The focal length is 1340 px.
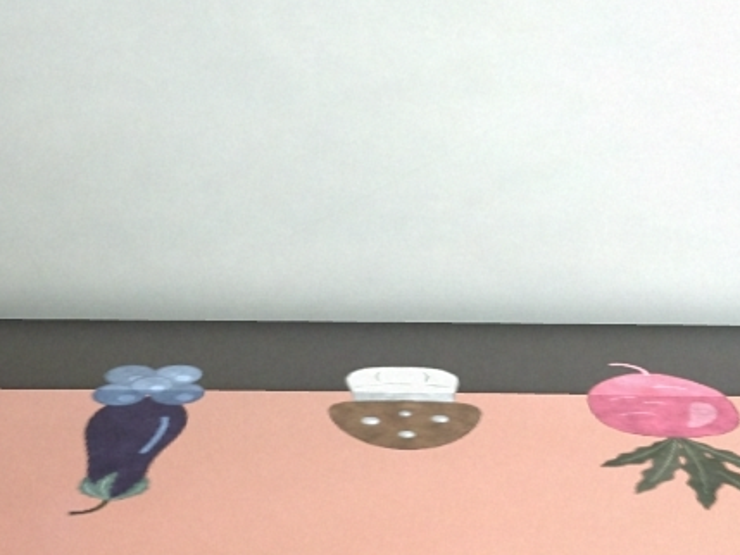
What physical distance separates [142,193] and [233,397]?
0.181 ft

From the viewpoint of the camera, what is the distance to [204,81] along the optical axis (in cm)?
27.6

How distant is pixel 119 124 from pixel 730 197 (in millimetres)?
129

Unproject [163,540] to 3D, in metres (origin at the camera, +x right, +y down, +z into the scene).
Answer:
(-0.032, 0.041, 0.205)

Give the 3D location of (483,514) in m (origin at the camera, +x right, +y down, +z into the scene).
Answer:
(0.018, 0.038, 0.213)

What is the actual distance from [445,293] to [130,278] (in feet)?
0.225

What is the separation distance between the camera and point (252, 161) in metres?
0.281

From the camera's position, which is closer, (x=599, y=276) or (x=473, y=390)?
(x=473, y=390)

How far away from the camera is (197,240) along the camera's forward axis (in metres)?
0.287

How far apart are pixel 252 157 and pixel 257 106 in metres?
0.011

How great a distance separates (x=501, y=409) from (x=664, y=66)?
0.264ft

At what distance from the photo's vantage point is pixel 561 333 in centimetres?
28.7

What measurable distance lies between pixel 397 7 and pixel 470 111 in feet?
0.084

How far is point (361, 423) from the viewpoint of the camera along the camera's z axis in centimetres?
24.4

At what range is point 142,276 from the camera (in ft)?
0.950

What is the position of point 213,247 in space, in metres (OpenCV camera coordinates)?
(-0.034, -0.006, 0.288)

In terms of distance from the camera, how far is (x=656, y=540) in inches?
8.13

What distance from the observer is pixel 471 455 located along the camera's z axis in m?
0.232

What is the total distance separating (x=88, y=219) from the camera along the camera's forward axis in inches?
11.23
